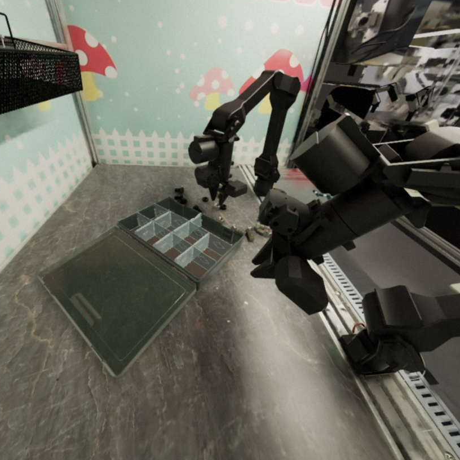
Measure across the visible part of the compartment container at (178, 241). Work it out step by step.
True size ~ 40.6 cm
Opposite edges: (75, 328), (217, 221)
Size in the image = sqrt((217 - 75)**2 + (328 - 221)**2) = 178 px
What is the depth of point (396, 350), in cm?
27.8
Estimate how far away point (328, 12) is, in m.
0.77
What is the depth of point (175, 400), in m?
0.31
